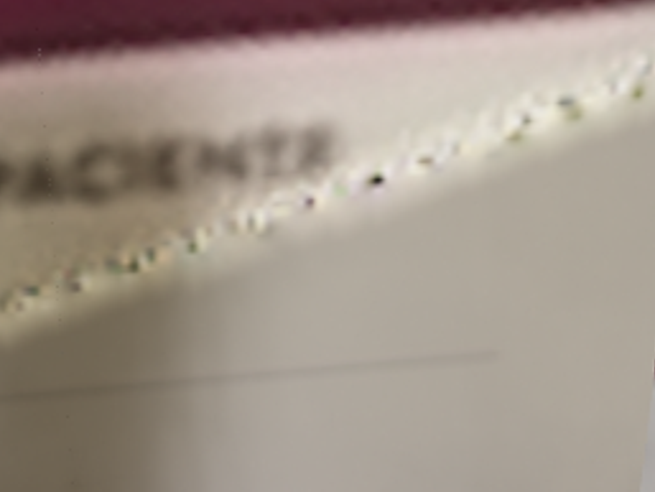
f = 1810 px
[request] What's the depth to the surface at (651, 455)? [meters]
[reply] 0.097 meters, roughly.
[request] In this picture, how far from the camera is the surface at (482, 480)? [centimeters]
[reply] 9.6 centimeters.
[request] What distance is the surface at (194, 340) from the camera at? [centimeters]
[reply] Close to 8.8 centimeters.
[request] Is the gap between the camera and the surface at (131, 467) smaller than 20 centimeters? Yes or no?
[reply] Yes
